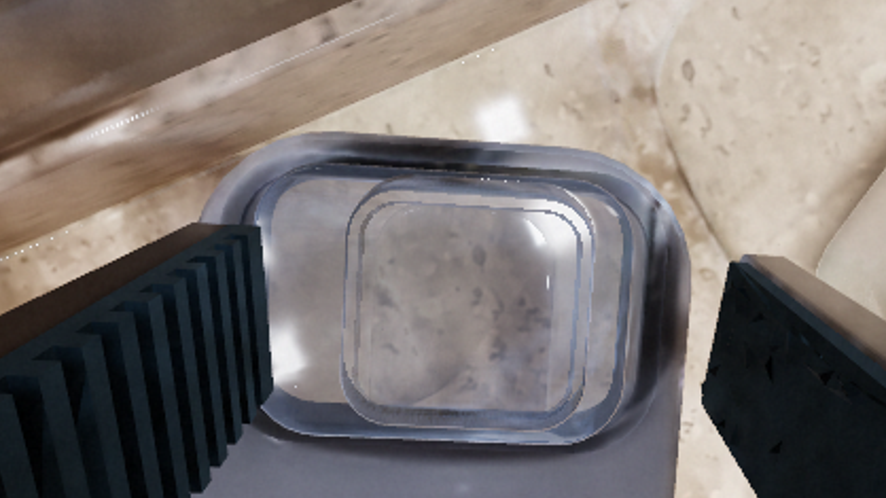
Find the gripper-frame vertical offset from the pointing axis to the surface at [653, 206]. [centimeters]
up 0.8 cm

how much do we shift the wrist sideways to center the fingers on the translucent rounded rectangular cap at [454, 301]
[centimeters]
left 0.6 cm

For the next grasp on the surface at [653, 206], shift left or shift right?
right

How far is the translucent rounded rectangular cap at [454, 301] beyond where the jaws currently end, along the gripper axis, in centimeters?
1.0 cm

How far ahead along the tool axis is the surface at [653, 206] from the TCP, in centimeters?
3.2 cm

